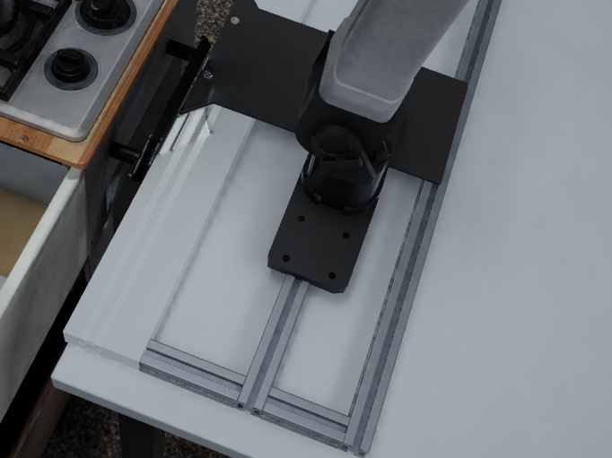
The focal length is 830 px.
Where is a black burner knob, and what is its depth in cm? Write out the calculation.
Location: (64, 63)
Edge pixels: (51, 66), (90, 66)
Apparent size = 90 − 51 = 39 px
Real size ≈ 3.5 cm
Depth = focal length × real size ÷ apparent size = 830 × 3.5 ÷ 39 = 74.5 cm
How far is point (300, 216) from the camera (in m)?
0.698
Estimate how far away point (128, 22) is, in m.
0.813
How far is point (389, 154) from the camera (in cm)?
67.0
